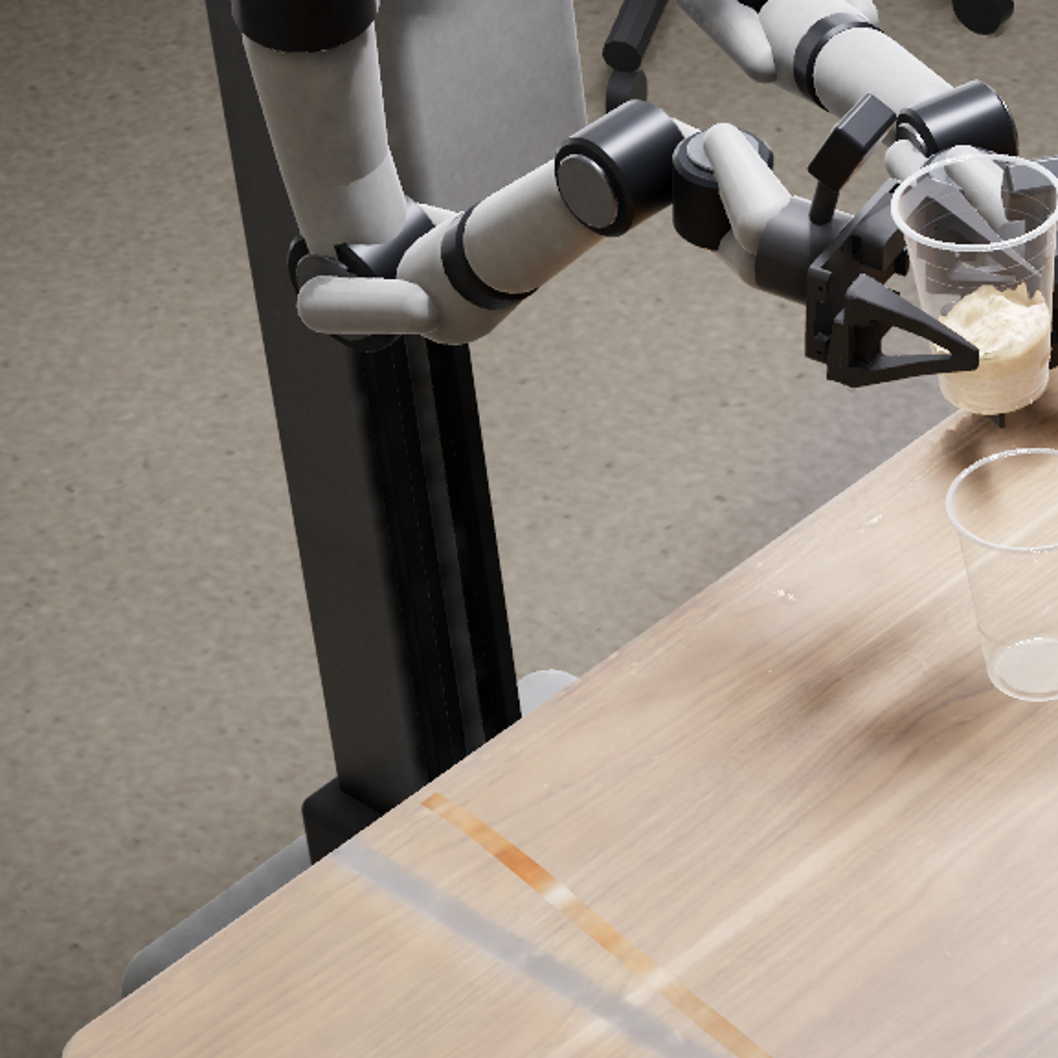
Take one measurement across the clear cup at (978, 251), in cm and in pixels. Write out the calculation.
Physical size ≈ 14.3 cm
Edges: (978, 154), (978, 410)
Size in pixels = 410 - 154 = 256 px
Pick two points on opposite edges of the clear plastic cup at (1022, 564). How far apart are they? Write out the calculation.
Physical size ≈ 14.3 cm
Edges: (1008, 695), (1035, 448)
Size in pixels = √((1035 - 1008)² + (695 - 448)²) = 248 px
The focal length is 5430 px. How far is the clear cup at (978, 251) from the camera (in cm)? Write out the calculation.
Distance from the camera = focal length · physical size / size in pixels = 5430 · 14.3 / 256 = 303.3 cm
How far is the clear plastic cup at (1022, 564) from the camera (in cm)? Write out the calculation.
Distance from the camera = focal length · physical size / size in pixels = 5430 · 14.3 / 248 = 313.1 cm
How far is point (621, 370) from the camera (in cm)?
487.4
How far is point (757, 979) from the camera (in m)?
2.945
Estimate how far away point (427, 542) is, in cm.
382.1
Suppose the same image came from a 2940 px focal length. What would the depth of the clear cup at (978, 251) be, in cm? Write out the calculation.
Distance from the camera = focal length · physical size / size in pixels = 2940 · 14.3 / 256 = 164.2 cm
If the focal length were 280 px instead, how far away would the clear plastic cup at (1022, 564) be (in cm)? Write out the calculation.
Distance from the camera = focal length · physical size / size in pixels = 280 · 14.3 / 248 = 16.1 cm
